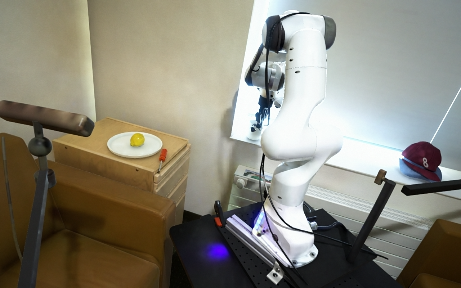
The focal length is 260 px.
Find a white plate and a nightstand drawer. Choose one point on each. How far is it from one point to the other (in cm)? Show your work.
White plate: at (120, 145), depth: about 129.6 cm
Nightstand drawer: at (182, 185), depth: about 155.3 cm
Offset across the image: about 35.9 cm
Depth offset = 155.3 - 129.6 = 25.7 cm
Distance = sqrt(offset across the image^2 + depth offset^2) = sqrt(35.9^2 + 25.7^2) = 44.2 cm
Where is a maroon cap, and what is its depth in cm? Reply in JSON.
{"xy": [403, 169], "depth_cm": 142.0}
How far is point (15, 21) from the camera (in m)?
1.125
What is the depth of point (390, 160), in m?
1.603
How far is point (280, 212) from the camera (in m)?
0.771
